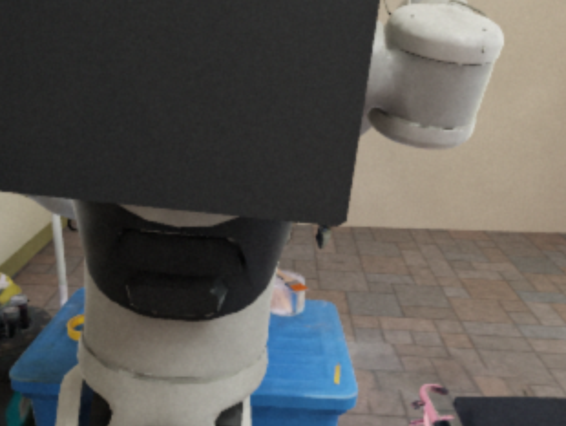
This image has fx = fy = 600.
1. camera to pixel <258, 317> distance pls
0.661 m.
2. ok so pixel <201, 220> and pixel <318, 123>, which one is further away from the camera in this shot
Pixel <201, 220>.
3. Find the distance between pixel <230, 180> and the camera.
0.461 m.
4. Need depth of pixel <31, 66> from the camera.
0.434 m.
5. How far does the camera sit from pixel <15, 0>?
0.426 m.
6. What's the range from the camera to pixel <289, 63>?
0.452 m.
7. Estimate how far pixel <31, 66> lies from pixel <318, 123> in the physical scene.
0.210 m.
